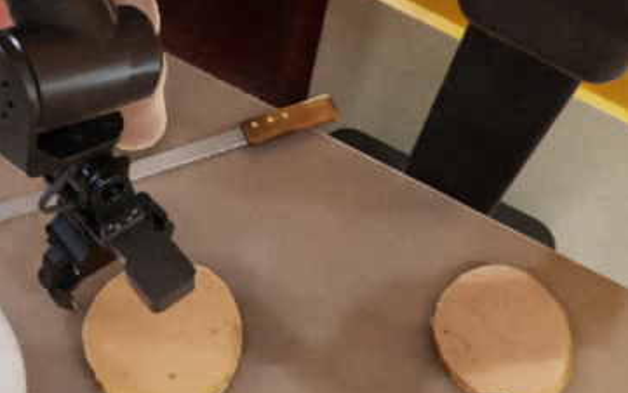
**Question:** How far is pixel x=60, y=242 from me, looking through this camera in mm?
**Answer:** 762 mm

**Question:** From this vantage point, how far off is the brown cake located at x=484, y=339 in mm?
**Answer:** 880 mm

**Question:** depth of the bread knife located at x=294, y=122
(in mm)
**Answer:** 996 mm

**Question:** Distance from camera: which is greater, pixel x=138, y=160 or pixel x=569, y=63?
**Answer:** pixel x=138, y=160

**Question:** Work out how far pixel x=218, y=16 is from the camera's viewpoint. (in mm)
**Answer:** 1954 mm

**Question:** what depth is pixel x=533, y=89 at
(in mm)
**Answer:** 1022 mm

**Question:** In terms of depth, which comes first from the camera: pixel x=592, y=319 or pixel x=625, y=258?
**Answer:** pixel x=592, y=319

